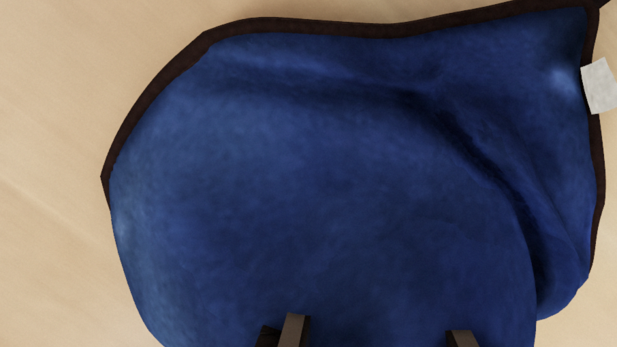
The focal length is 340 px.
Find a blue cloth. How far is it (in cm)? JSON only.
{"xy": [439, 189], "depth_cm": 10.6}
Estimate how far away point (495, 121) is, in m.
0.122
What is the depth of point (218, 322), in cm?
10.0
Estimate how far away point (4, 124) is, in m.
0.164
